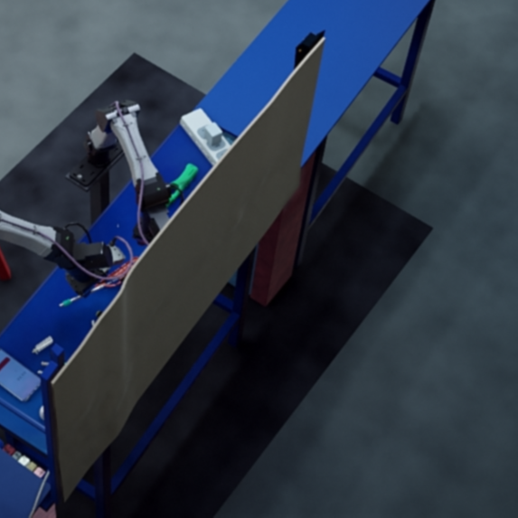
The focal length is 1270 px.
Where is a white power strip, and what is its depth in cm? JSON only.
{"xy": [208, 145], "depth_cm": 373.7}
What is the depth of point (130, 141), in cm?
326.0
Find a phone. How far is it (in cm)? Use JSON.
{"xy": [9, 372], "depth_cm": 330.2}
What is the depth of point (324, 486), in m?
3.94
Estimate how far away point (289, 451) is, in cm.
400.9
